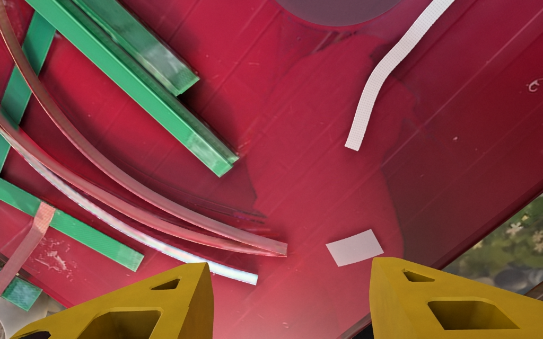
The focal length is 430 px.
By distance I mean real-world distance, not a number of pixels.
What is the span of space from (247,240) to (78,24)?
16.7 cm

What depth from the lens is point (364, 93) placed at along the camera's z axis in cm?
24.3

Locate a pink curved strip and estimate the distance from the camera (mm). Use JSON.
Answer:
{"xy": [249, 237], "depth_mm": 287}

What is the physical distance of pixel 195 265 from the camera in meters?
0.088

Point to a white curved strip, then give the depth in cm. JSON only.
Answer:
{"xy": [68, 192], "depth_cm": 28.6}

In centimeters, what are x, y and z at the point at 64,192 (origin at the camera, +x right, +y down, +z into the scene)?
(-13.7, 1.5, 28.3)

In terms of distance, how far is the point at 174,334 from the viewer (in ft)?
0.205

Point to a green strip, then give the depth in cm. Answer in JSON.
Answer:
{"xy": [164, 111], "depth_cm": 25.9}

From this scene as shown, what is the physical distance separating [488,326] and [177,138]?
221 mm

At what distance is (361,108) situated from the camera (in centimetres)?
24.5

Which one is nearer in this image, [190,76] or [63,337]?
[63,337]

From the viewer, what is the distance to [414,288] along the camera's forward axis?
7.4cm

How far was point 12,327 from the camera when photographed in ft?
2.736

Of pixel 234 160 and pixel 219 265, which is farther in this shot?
pixel 219 265

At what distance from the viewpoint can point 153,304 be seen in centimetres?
7.2

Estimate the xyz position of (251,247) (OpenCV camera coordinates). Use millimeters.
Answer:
(-13, 53, 290)

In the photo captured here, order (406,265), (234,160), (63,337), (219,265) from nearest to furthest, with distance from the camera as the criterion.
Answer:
(63,337)
(406,265)
(234,160)
(219,265)

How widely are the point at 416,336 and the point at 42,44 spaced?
0.274 m

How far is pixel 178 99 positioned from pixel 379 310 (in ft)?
0.659

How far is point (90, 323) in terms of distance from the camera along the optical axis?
0.219ft
